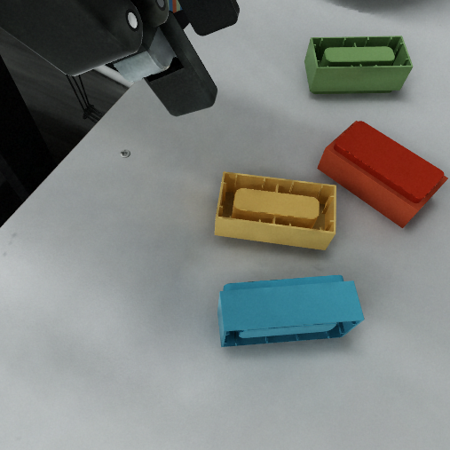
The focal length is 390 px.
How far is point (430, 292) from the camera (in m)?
0.215
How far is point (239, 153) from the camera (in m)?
0.260
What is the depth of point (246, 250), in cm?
22.8
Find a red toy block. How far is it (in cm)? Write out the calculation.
Position in the image: (358, 165)
Opposite edges: (335, 138), (426, 202)
Apparent size = √((426 - 335)² + (202 - 138)²) = 111 px
True size ≈ 6.2 cm
Depth = focal length · true size / apparent size = 390 · 6.2 / 111 = 21.8 cm
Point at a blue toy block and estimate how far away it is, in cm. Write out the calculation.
Position in the image: (256, 311)
Opposite edges: (217, 315), (360, 304)
Apparent size = √((360 - 217)² + (315 - 304)²) = 143 px
True size ≈ 6.6 cm
Depth = focal length · true size / apparent size = 390 · 6.6 / 143 = 18.0 cm
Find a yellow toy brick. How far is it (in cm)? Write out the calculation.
Position in the image: (259, 218)
Opposite edges: (217, 203), (336, 218)
Apparent size = √((336 - 217)² + (218 - 203)²) = 120 px
True size ≈ 6.8 cm
Depth = focal length · true size / apparent size = 390 · 6.8 / 120 = 22.1 cm
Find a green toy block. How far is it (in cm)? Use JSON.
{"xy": [343, 71], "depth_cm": 26.2}
